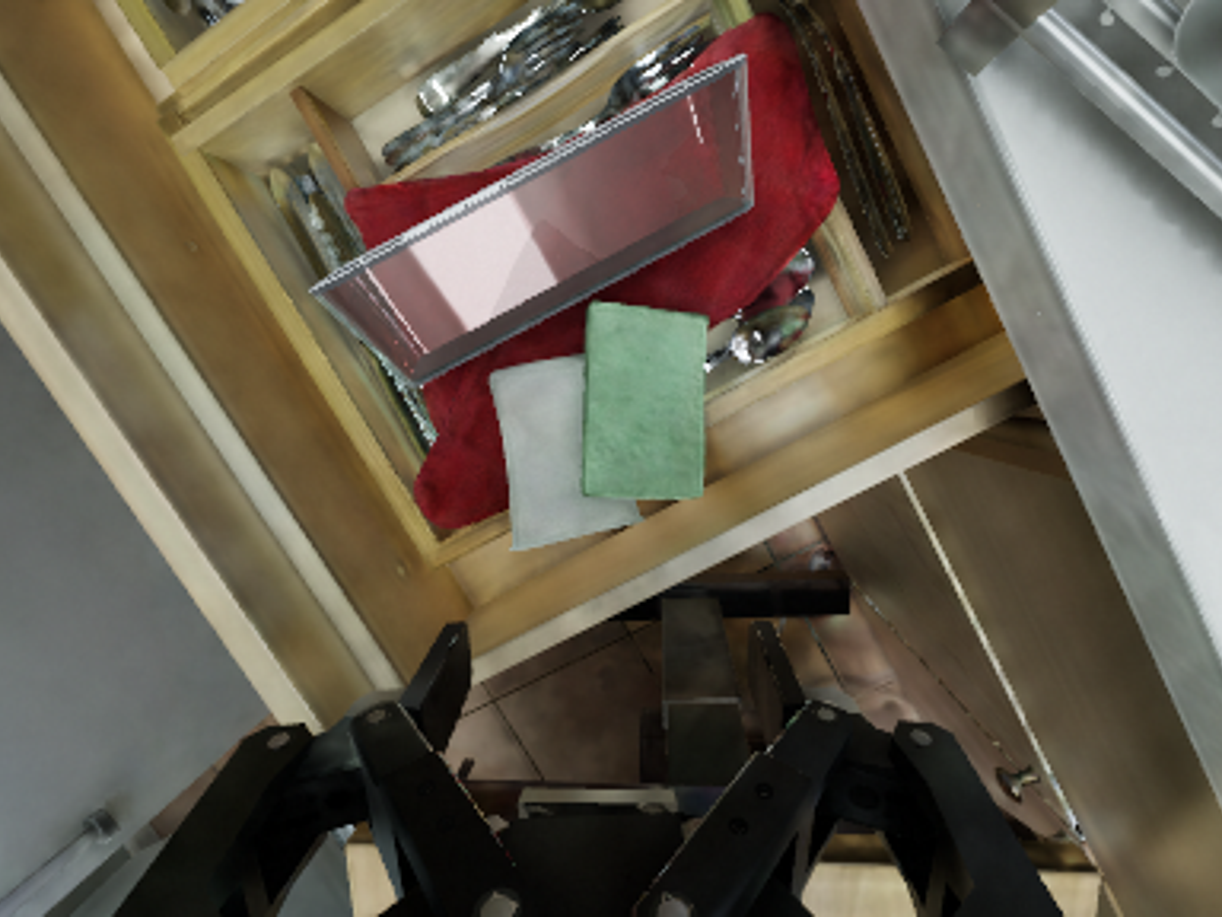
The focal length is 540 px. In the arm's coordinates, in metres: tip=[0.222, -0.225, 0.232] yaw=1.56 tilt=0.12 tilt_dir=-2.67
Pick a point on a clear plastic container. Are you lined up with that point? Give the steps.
Clear plastic container: at (434, 304)
Where the gripper would land: (631, 516)
Gap right in the picture ≈ -0.091 m
Gap up in the picture ≈ 0.114 m
Picture right, in the arm's axes = (cos(yaw), sin(yaw)) = (cos(1.56), sin(1.56)) = (0.011, 1.000)
Picture up, in the arm's axes = (-sin(yaw), cos(yaw)) = (-1.000, 0.011)
Move = gap right * picture right + gap up * picture up = -0.091 * (0.011, 1.000) + 0.114 * (-1.000, 0.011) = (-0.115, -0.090) m
Target = tip + move = (0.222, -0.225) + (-0.115, -0.090) = (0.107, -0.315) m
Distance to move = sqrt((-0.115)^2 + (-0.090)^2) = 0.146 m
Lined up (within 0.02 m)? 0.146 >= 0.02, so no
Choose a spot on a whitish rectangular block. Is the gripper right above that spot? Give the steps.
Whitish rectangular block: at (555, 399)
Where the gripper would land: (631, 516)
Gap right in the picture ≈ -0.043 m
Gap up in the picture ≈ 0.067 m
Picture right, in the arm's axes = (cos(yaw), sin(yaw)) = (cos(1.56), sin(1.56)) = (0.011, 1.000)
Picture up, in the arm's axes = (-sin(yaw), cos(yaw)) = (-1.000, 0.011)
Move = gap right * picture right + gap up * picture up = -0.043 * (0.011, 1.000) + 0.067 * (-1.000, 0.011) = (-0.067, -0.042) m
Target = tip + move = (0.222, -0.225) + (-0.067, -0.042) = (0.155, -0.267) m
Distance to move = sqrt((-0.067)^2 + (-0.042)^2) = 0.079 m
Lined up (within 0.02 m)? 0.079 >= 0.02, so no
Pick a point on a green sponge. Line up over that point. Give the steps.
Green sponge: at (641, 440)
Where the gripper would land: (631, 516)
Gap right in the picture ≈ 0.006 m
Gap up in the picture ≈ 0.045 m
Picture right, in the arm's axes = (cos(yaw), sin(yaw)) = (cos(1.56), sin(1.56)) = (0.011, 1.000)
Picture up, in the arm's axes = (-sin(yaw), cos(yaw)) = (-1.000, 0.011)
Move = gap right * picture right + gap up * picture up = 0.006 * (0.011, 1.000) + 0.045 * (-1.000, 0.011) = (-0.045, 0.006) m
Target = tip + move = (0.222, -0.225) + (-0.045, 0.006) = (0.177, -0.219) m
Distance to move = sqrt((-0.045)^2 + 0.006^2) = 0.045 m
Lined up already (within 0.02 m)? 0.045 >= 0.02, so no
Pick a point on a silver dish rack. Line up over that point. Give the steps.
Silver dish rack: at (984, 42)
Where the gripper would land: (631, 516)
Gap right in the picture ≈ 0.102 m
Gap up in the picture ≈ 0.169 m
Picture right, in the arm's axes = (cos(yaw), sin(yaw)) = (cos(1.56), sin(1.56)) = (0.011, 1.000)
Picture up, in the arm's axes = (-sin(yaw), cos(yaw)) = (-1.000, 0.011)
Move = gap right * picture right + gap up * picture up = 0.102 * (0.011, 1.000) + 0.169 * (-1.000, 0.011) = (-0.168, 0.104) m
Target = tip + move = (0.222, -0.225) + (-0.168, 0.104) = (0.054, -0.121) m
Distance to move = sqrt((-0.168)^2 + 0.104^2) = 0.198 m
Lined up already (within 0.02 m)? 0.198 >= 0.02, so no
